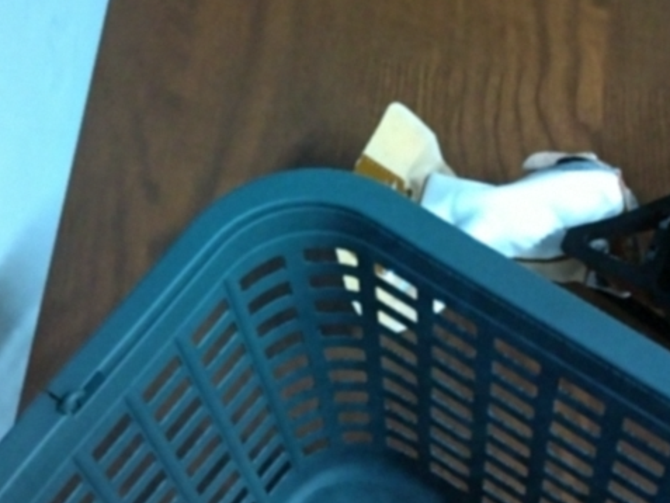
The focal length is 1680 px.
[INFO] the surface at column 143, row 385 depth value: 78.6 cm
[INFO] the dark grey plastic basket near column 372, row 218 camera distance: 78.1 cm
[INFO] the surface at column 354, row 38 depth from viewpoint: 116.8 cm
[INFO] the surface at column 493, row 205 observed depth: 98.4 cm
[INFO] sensor-to-surface at column 579, row 214 distance: 97.8 cm
